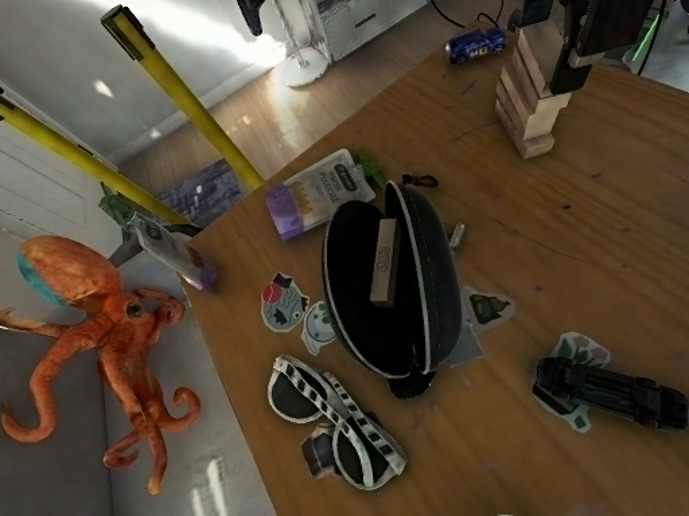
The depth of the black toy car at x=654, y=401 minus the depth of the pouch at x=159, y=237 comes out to -4 inches.
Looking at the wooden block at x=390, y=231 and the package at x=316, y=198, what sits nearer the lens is the wooden block.
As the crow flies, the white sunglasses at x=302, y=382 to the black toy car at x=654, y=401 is 9 inches.
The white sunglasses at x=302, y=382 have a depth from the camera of 10 inches.
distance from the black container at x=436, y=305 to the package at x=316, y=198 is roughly 7 inches
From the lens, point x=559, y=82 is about 9 inches away.
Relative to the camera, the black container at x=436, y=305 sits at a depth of 8 inches.
